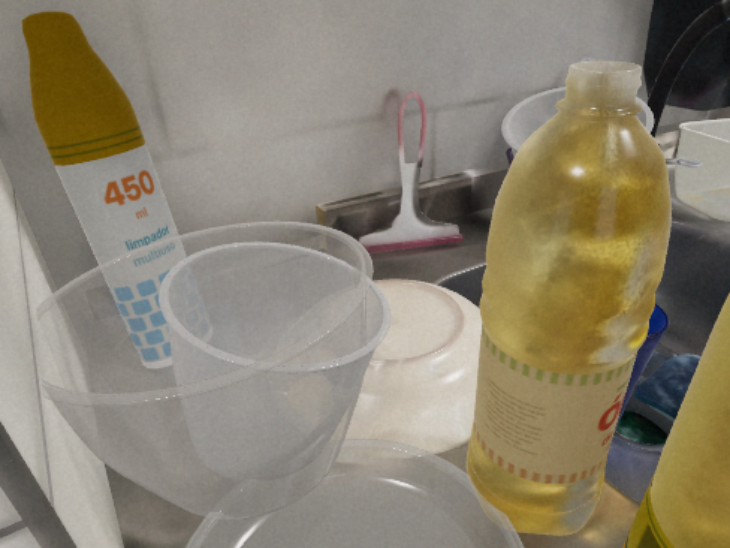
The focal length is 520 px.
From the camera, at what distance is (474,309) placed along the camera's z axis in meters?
0.423

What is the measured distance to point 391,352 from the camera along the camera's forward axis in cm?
37.0

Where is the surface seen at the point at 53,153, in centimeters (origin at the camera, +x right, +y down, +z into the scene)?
(-20.6, -7.9, 35.4)

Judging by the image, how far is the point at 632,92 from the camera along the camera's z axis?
0.599 ft

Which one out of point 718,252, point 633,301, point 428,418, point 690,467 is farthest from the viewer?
point 718,252

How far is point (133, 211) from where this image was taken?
38.5 cm

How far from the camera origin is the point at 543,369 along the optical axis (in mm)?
219

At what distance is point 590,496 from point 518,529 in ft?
0.140

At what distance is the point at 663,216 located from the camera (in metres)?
0.190

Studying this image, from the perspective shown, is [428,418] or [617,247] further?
[428,418]

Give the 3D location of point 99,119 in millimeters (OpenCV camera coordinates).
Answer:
(-176, -102, 356)

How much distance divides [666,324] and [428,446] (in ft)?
0.761

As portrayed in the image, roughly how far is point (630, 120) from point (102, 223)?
1.112 feet

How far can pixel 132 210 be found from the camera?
1.259 feet

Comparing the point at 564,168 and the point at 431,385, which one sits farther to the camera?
the point at 431,385

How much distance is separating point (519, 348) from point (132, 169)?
30.3 cm

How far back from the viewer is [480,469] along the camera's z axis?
280mm
